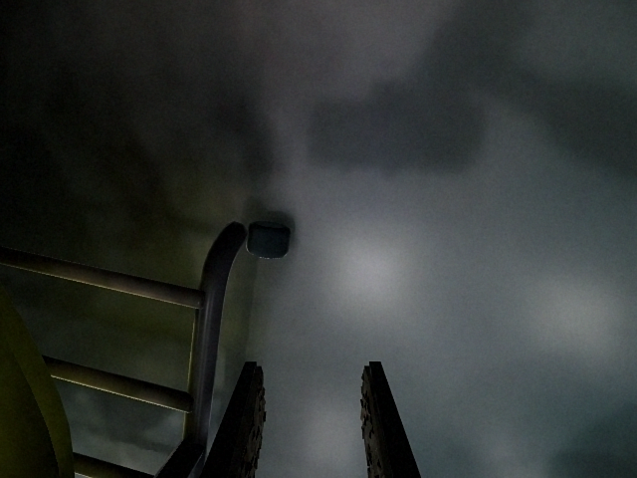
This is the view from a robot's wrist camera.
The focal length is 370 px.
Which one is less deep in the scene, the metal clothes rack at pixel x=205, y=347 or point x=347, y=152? The metal clothes rack at pixel x=205, y=347
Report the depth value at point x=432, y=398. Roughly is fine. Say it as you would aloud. Seventeen inches
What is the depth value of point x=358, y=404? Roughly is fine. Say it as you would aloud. Seventeen inches
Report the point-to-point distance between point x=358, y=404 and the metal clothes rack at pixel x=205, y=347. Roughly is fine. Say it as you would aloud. Eight inches
